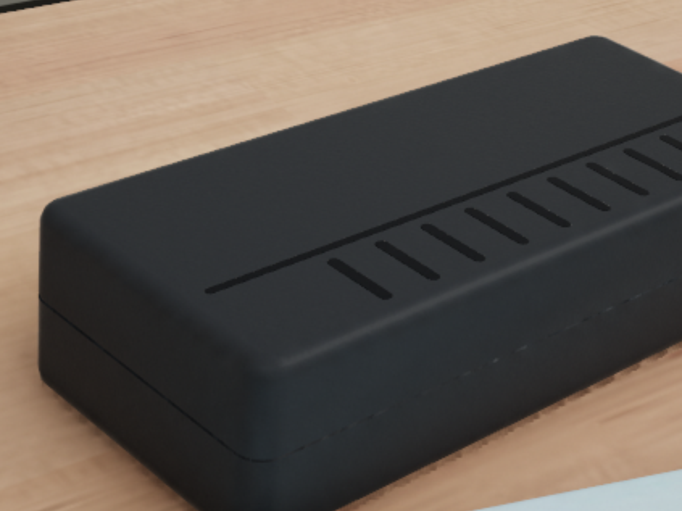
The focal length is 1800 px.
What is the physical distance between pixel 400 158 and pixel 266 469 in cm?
6.3

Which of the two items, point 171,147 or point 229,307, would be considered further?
point 171,147

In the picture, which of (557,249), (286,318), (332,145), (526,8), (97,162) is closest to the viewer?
(286,318)

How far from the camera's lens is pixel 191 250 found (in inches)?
9.63

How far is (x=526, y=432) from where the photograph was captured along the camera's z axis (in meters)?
0.27

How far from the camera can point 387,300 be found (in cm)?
23.8

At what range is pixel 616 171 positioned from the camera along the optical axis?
27.7cm

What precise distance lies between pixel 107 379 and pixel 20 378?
2.4cm

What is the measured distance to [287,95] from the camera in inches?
14.21

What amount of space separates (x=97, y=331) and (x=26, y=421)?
0.02m

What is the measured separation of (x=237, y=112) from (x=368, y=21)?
0.06 m

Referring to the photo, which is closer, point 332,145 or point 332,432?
point 332,432

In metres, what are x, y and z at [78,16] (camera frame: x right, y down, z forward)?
(-0.056, -0.051, 0.385)

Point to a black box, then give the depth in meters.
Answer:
(187,336), 0.231 meters

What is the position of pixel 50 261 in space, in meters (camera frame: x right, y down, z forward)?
(-0.041, 0.001, 0.253)

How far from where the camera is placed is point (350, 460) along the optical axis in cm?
24.1

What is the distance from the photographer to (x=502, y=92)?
298 millimetres

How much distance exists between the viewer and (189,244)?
0.25 metres
